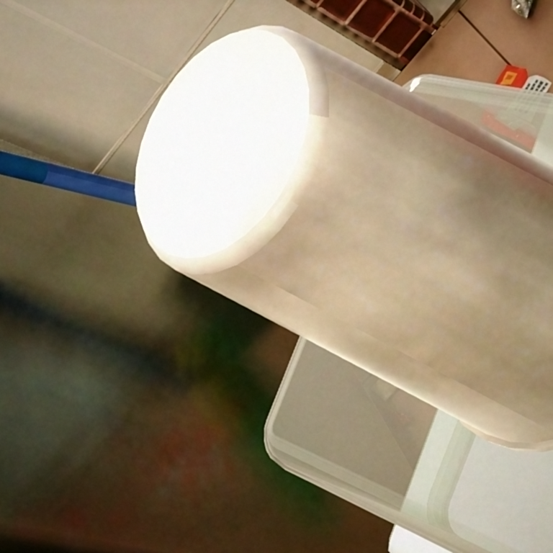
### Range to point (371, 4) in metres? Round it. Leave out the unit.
1.7

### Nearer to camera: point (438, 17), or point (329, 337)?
point (329, 337)

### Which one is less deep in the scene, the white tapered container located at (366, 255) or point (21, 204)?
white tapered container located at (366, 255)

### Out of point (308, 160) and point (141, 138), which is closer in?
point (308, 160)

